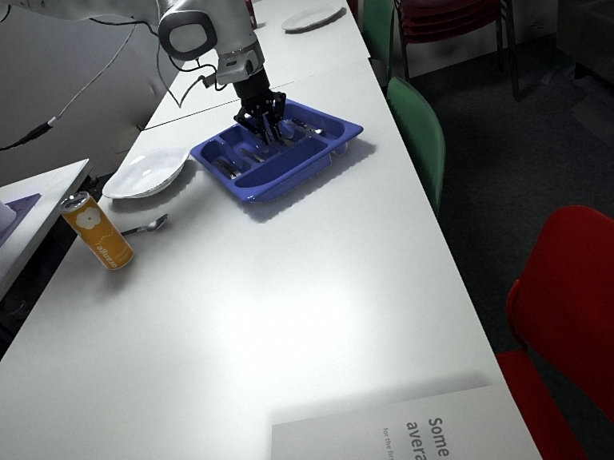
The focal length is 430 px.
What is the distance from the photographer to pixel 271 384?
0.523m

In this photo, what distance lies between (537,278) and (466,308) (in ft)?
0.644

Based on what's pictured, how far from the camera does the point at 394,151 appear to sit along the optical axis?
832mm

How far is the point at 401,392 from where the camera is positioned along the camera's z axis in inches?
18.30

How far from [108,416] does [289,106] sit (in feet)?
2.539

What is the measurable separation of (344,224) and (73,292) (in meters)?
0.522

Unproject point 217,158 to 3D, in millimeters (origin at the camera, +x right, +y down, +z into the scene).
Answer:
(-217, -174, 1050)

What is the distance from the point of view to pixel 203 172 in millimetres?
1019

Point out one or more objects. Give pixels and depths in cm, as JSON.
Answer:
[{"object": "orange drink can", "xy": [100, 230], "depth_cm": 76.8}, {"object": "white plate", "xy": [312, 16], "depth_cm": 180.1}, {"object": "white bowl", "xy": [143, 169], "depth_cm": 111.1}]

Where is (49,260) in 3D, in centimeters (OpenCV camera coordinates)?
(-66.7, 8.0, 111.7)

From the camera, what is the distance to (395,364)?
492mm

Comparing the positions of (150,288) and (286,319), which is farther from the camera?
(150,288)

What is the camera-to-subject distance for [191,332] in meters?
0.631

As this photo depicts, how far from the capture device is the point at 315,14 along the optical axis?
180.4 centimetres

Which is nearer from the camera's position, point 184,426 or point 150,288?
point 184,426

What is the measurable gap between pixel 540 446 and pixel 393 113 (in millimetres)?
755

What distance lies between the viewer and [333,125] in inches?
36.56

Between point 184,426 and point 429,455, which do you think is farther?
point 184,426
